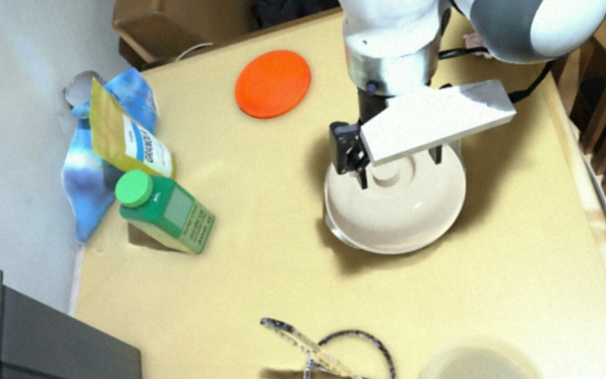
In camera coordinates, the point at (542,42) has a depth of 16.7 in.
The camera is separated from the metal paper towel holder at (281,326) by 23.2 in.
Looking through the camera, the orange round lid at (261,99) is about 44.2 in away.
